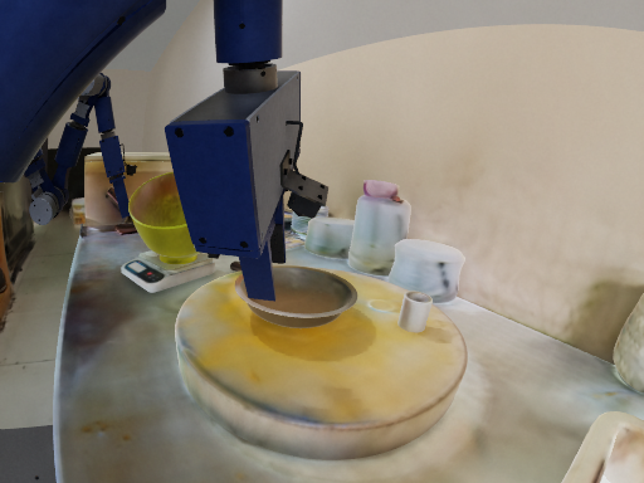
Which is farther away in this picture, the white kitchen scale near (144, 269) or the pink round container near (390, 193)? -> The pink round container is the farther one.
Find which of pixel (201, 257) and pixel (639, 355) lies farther from the camera. -> The farther one is pixel (201, 257).
which of pixel (297, 316) and pixel (210, 312) does the camera see from farther away -> It would be pixel (210, 312).
depth from camera for the white hollow cylinder near (411, 306) -> 41.1 cm from the camera.
the depth at pixel (337, 438)? -> Looks like 24.2 cm.
Please report the distance between the lens and pixel (427, 342). -> I'd estimate 39.3 cm.
what is distance of pixel (320, 346) to the camera -> 36.4 cm.
